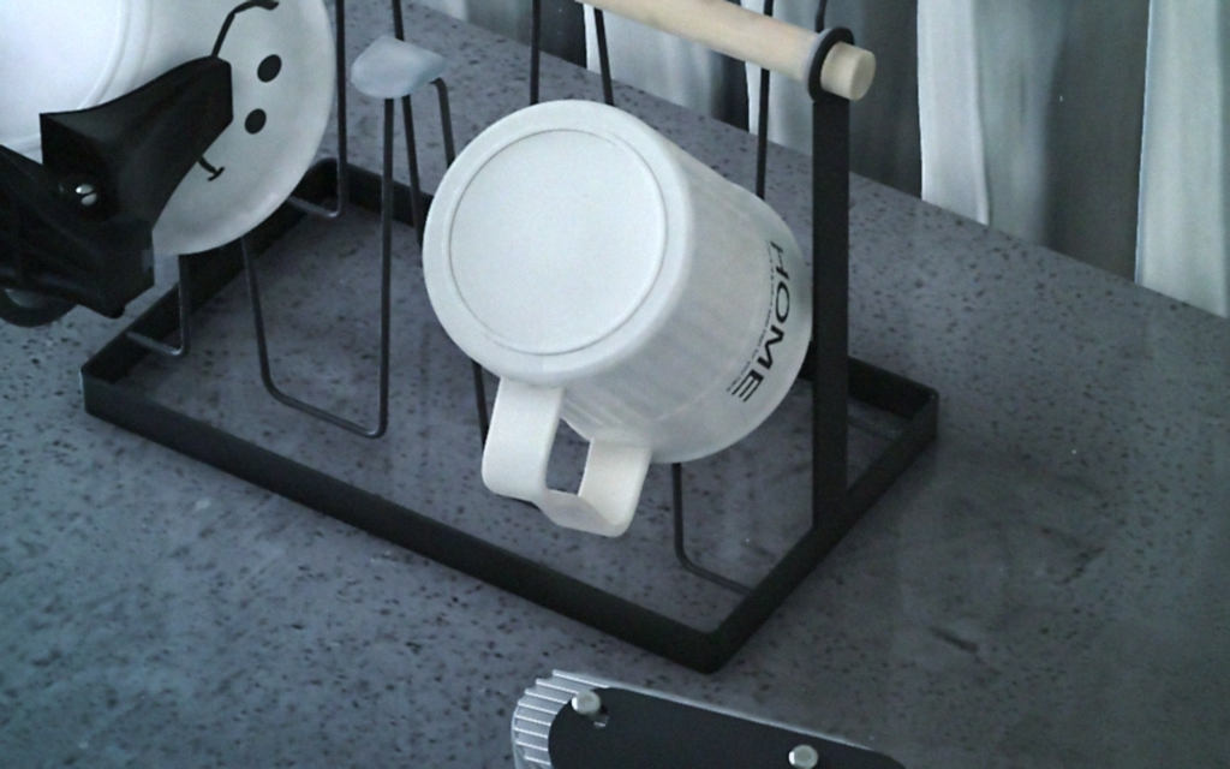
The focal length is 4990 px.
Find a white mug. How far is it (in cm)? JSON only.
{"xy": [640, 339], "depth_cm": 128.5}
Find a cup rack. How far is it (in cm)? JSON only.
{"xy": [768, 46], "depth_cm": 132.4}
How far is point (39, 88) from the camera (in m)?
1.310
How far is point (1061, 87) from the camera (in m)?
1.547
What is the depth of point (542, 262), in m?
1.298
